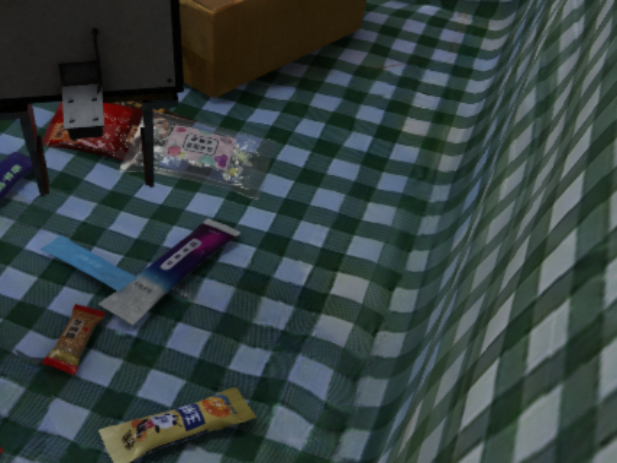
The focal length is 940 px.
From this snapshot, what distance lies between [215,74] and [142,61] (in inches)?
15.64

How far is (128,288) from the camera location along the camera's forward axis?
81.2 centimetres

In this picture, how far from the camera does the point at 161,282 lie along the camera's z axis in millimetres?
817

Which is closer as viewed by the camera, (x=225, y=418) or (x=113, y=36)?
(x=113, y=36)

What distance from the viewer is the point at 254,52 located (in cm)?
107.1

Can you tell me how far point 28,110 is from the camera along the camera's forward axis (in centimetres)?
66.2

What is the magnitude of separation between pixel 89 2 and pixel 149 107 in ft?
0.308

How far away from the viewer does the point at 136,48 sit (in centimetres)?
63.8

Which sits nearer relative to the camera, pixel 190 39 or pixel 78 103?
pixel 78 103

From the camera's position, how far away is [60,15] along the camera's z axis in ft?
2.007

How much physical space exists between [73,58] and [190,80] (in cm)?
44.0

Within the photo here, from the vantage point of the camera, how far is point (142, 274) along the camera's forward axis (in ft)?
2.707

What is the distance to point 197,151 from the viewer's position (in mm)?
953

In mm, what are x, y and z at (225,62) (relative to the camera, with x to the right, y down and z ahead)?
(-93, -187, 1041)

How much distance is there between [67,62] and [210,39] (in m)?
0.389

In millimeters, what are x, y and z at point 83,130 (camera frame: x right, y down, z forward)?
(-154, -69, 639)

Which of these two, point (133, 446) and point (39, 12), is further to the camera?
point (133, 446)
